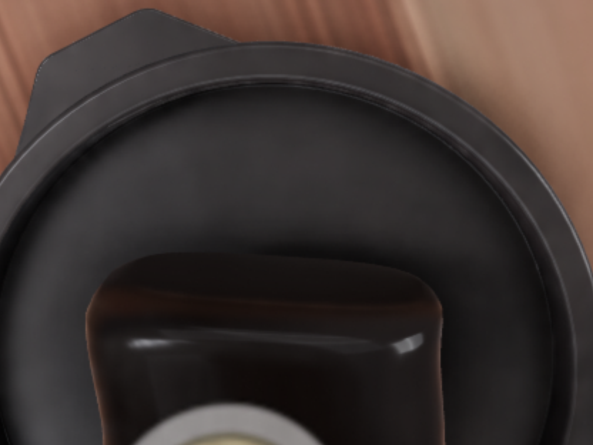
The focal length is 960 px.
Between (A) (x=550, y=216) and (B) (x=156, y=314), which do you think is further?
(A) (x=550, y=216)

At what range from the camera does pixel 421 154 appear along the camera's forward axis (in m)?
0.097

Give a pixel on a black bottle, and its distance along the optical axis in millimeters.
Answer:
(284, 390), 69 millimeters

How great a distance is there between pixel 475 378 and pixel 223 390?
4.0cm

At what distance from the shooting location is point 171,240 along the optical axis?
0.322ft

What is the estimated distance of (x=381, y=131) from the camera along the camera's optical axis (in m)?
0.096

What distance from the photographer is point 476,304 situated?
99mm

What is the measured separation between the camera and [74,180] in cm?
9.8

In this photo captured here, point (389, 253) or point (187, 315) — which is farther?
point (389, 253)

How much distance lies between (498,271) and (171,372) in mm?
42

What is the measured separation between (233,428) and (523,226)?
4.1 centimetres

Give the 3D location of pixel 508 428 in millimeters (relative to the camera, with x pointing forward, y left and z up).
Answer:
(102, -22, -22)

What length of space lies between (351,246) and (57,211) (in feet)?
0.099

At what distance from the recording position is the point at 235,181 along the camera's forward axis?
0.318 feet

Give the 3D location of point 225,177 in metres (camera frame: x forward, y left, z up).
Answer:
(0.097, 0.007, 0.005)

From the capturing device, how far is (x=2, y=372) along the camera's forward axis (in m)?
0.102

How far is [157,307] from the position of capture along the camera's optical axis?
7.1 centimetres
